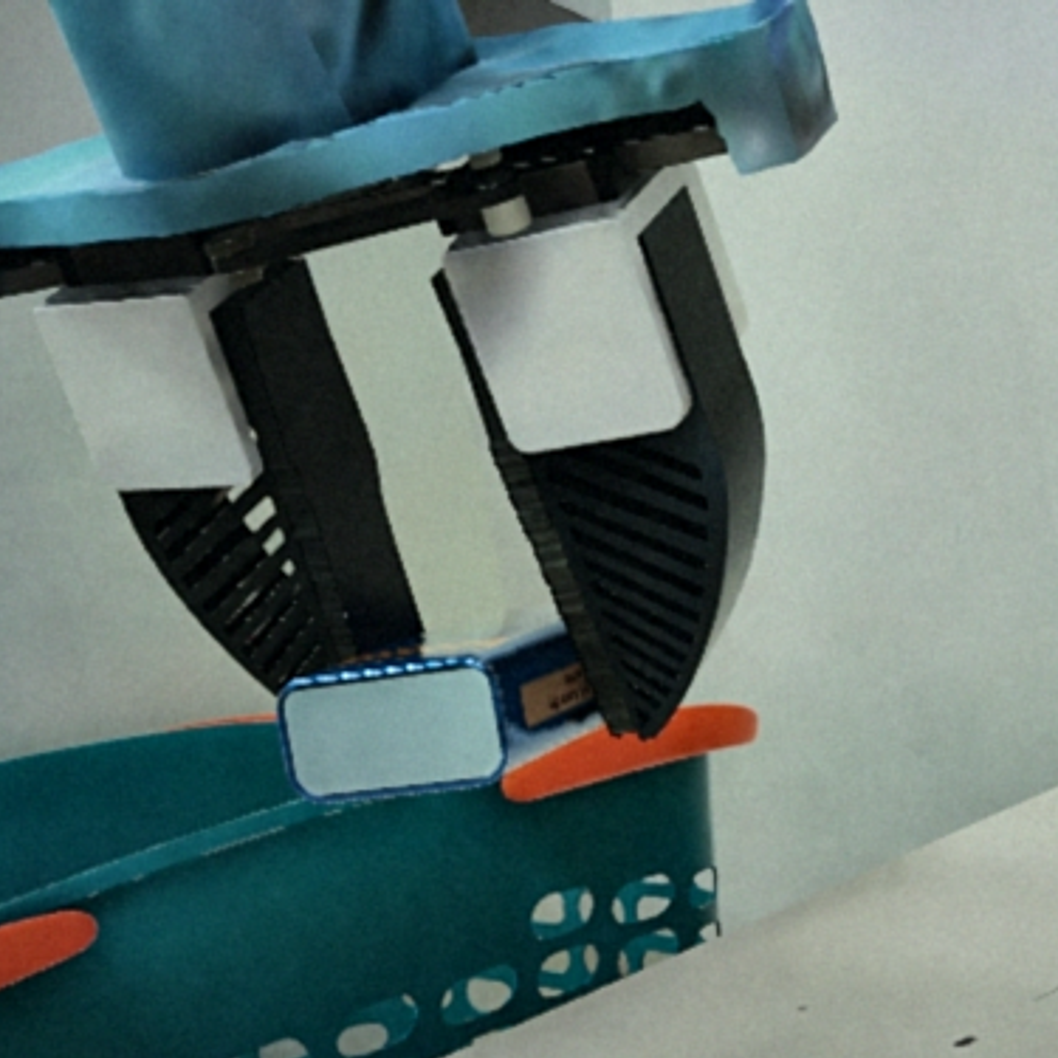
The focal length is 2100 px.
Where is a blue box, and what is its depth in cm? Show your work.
Position in the image: (497, 672)
Opposite edges: (285, 765), (580, 667)
Apparent size = sqrt((580 - 285)^2 + (765 - 667)^2) = 311 px
Real size ≈ 5.0 cm
Depth = focal length * real size / apparent size = 2100 * 5.0 / 311 = 33.8 cm
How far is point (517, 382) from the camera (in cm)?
32.4
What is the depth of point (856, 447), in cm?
76.5
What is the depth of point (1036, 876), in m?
0.598
